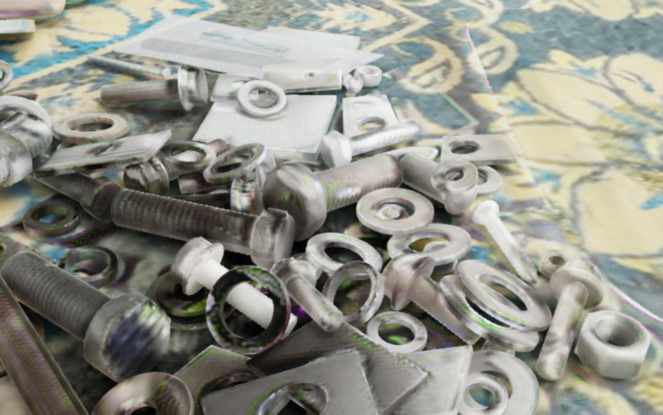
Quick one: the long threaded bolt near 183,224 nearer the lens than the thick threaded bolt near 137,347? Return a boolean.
false
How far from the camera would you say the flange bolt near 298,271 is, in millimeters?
189 millimetres
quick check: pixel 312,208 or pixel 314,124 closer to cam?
pixel 312,208
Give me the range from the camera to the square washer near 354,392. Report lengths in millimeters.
158 millimetres
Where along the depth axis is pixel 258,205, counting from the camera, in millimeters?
216 millimetres
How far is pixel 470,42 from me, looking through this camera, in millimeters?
341 millimetres
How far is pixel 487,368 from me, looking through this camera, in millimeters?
171 millimetres
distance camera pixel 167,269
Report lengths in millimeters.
203 millimetres
